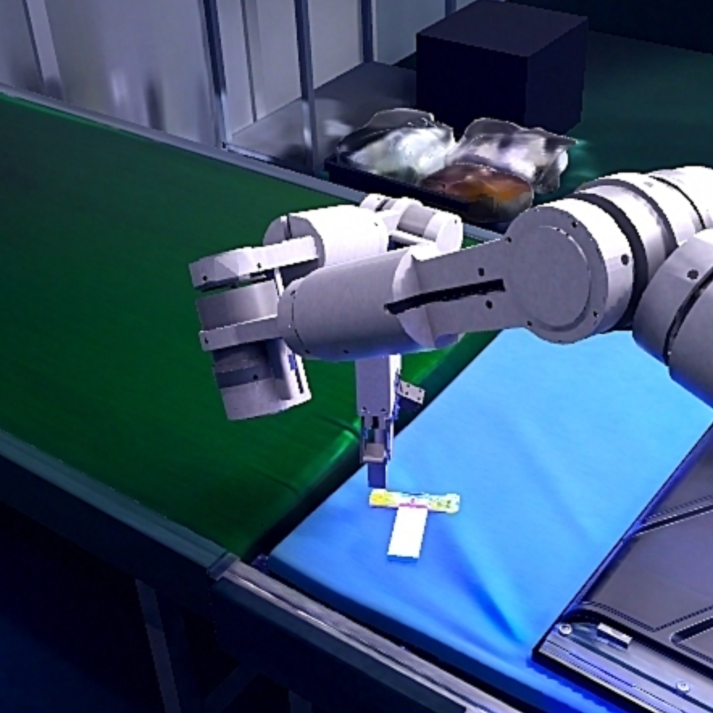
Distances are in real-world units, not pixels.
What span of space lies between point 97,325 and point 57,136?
30.96 inches

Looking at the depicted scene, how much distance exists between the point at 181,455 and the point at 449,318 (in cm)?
91.1

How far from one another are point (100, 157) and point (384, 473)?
4.236 feet

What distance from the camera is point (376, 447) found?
1.353 m

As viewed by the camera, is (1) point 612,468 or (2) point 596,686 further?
(1) point 612,468

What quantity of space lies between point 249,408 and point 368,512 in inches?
21.13

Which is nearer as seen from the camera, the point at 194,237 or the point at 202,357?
the point at 202,357

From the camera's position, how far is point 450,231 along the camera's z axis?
3.833 ft

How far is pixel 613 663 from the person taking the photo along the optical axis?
1.206m

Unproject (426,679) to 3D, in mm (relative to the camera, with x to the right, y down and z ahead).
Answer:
(79, 363, 1252)

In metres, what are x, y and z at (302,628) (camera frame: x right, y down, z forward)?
(-0.064, 0.320, 1.315)

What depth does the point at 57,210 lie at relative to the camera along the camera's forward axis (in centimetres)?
219.9

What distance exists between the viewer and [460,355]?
1774 millimetres

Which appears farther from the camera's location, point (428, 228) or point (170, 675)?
point (170, 675)

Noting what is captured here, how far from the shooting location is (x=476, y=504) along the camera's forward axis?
1.449 meters

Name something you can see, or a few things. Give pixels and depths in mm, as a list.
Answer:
- circuit board (413, 526): 1412 mm

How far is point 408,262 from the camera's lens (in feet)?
2.473

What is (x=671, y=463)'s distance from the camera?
1491mm
